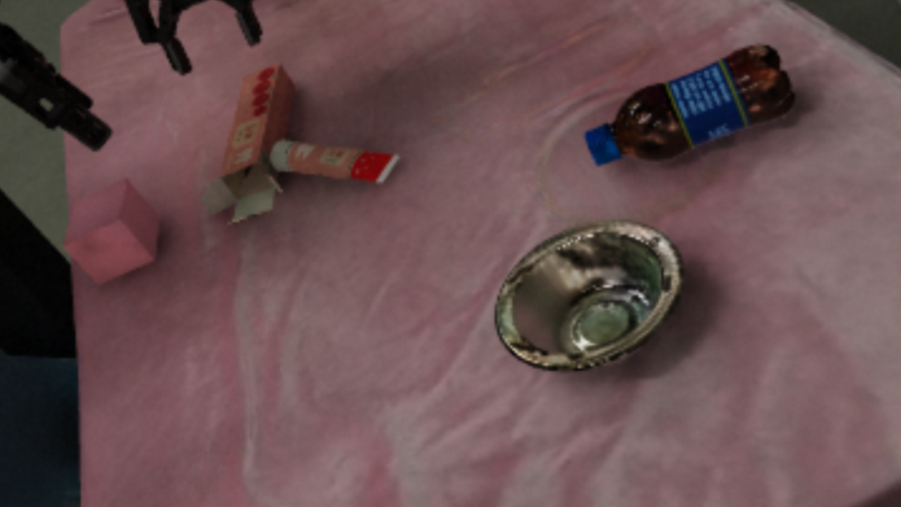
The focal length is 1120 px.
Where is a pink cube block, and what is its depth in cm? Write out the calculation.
Location: (112, 250)
Opposite edges: (68, 253), (153, 211)
Apparent span = √((153 - 68)² + (253 - 211)²) = 95 px
Actual span ≈ 10.2 cm
Depth = focal length · actual span / apparent span = 1120 · 10.2 / 95 = 120.3 cm
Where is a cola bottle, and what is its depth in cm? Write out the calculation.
Location: (710, 89)
Opposite edges: (688, 73), (714, 141)
Apparent span = √((714 - 688)² + (141 - 73)²) = 73 px
Actual span ≈ 5.4 cm
Depth = focal length · actual span / apparent span = 1120 · 5.4 / 73 = 82.8 cm
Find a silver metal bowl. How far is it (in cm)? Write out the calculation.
Location: (586, 319)
Opposite edges: (497, 295), (681, 295)
Apparent span = 681 - 497 = 184 px
Actual span ≈ 13.0 cm
Depth = focal length · actual span / apparent span = 1120 · 13.0 / 184 = 79.1 cm
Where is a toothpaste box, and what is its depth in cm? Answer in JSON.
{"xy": [243, 145], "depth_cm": 114.7}
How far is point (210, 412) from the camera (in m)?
0.938
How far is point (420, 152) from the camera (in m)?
1.043
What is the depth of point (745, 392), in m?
0.690
